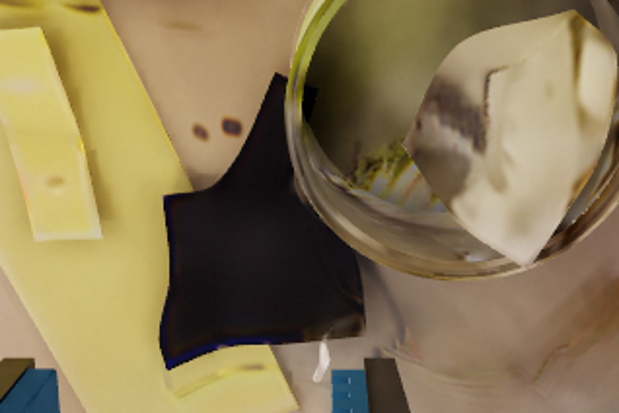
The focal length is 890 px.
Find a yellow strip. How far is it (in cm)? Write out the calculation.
Pixel: (28, 98)
Opposite edges: (6, 29), (75, 239)
Apparent span = √((75 - 6)² + (239 - 29)²) = 221 px
Physical span ≈ 6.3 cm
Distance from the camera = focal length · physical span / apparent span = 890 · 6.3 / 221 = 25.4 cm
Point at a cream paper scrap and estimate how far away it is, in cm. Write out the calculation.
Pixel: (491, 170)
Opposite edges: (452, 215), (583, 18)
Apparent span = √((583 - 452)² + (215 - 18)²) = 237 px
Physical span ≈ 5.6 cm
Distance from the camera = focal length · physical span / apparent span = 890 · 5.6 / 237 = 21.0 cm
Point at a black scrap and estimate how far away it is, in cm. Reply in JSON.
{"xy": [244, 250], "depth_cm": 26.9}
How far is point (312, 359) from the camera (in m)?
0.29
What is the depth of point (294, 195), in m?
0.27
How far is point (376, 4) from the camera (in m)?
0.24
